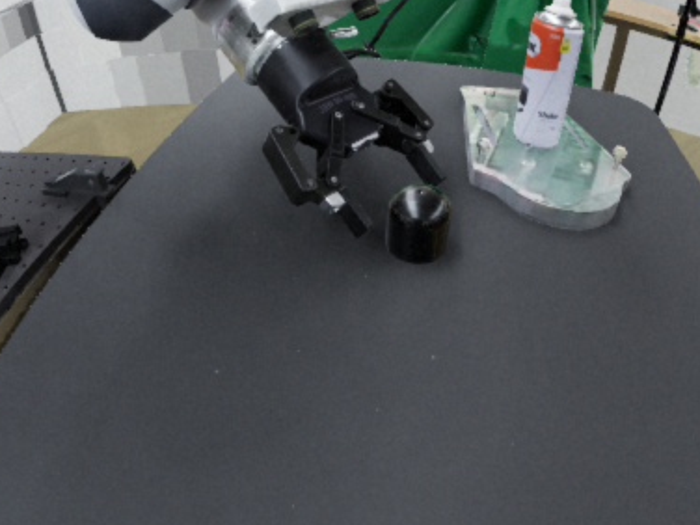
the black lid at x=408, y=233 vs the translucent slab at x=507, y=170 nearer ... the black lid
the black lid at x=408, y=233 grasp width ... 5.0 cm
point-to-point distance the black lid at x=408, y=233–the translucent slab at x=507, y=170 ... 15.5 cm
the spray can at x=557, y=38 observed depth ... 36.8 cm
